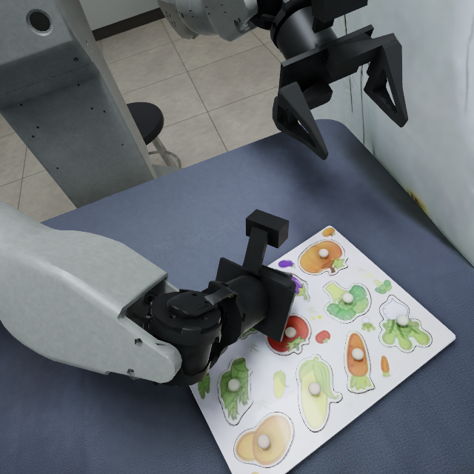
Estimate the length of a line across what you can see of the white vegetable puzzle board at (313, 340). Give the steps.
Real size ~ 29.6 cm
Endpoints: (208, 424), (391, 279)
Size in the image = sqrt((391 - 208)**2 + (424 - 279)**2) = 233 px
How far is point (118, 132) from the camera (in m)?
0.688
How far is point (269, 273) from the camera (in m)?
0.426
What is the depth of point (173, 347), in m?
0.285
